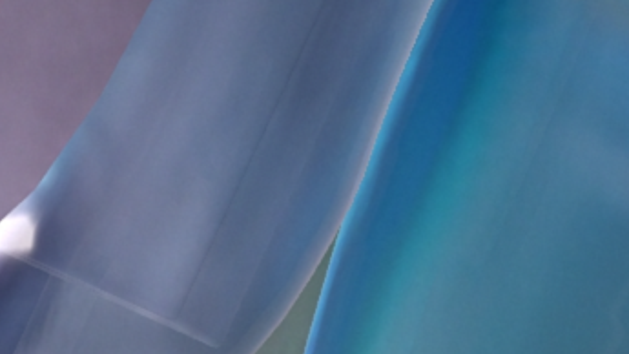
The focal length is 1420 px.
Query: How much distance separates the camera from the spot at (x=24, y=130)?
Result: I'd say 3.7 inches.
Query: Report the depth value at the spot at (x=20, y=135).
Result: Looks like 3.7 inches.
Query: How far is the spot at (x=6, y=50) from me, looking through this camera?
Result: Somewhere near 3.7 inches.
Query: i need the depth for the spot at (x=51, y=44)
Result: 3.7 inches.
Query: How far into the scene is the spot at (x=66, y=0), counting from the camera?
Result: That's 3.7 inches.
